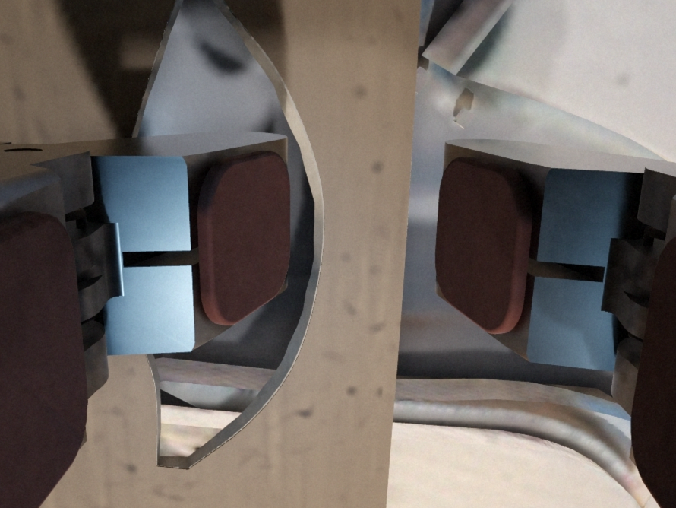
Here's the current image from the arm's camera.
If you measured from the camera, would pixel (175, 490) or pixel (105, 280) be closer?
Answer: Pixel (105, 280)
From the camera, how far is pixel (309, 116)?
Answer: ~14.1 centimetres
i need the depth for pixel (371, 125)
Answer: ~14.4 centimetres
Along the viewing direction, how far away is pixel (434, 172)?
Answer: ~18.4 centimetres
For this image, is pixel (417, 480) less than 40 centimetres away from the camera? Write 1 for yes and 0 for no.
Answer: 1
